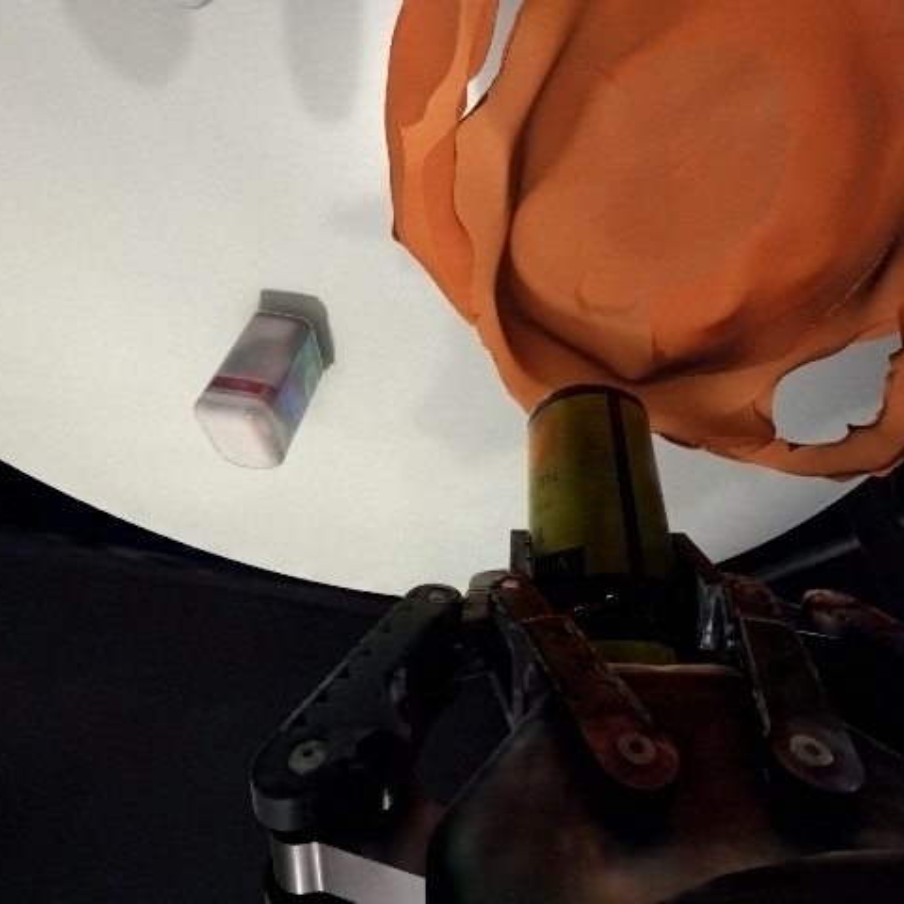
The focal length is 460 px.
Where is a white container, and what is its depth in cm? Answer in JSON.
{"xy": [255, 377], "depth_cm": 27.7}
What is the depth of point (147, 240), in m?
0.281
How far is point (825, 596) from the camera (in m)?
0.117
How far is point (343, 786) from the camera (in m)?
0.067
